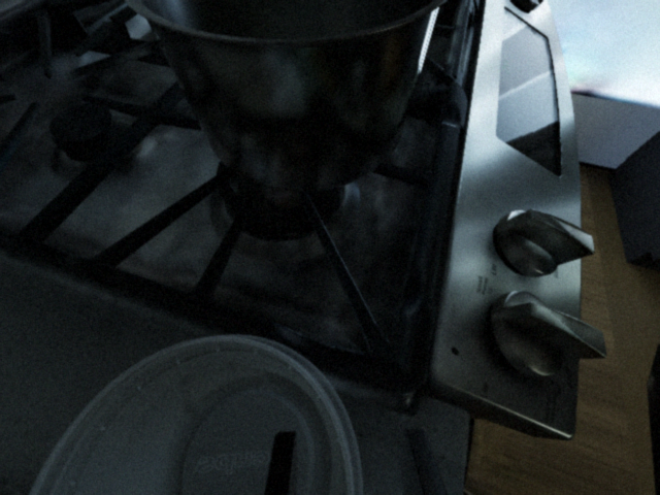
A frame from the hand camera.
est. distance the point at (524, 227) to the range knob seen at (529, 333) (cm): 7.1
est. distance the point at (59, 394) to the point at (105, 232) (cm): 15.4
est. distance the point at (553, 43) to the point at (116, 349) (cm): 63.9
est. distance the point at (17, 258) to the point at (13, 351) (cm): 6.8
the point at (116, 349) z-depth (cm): 19.2
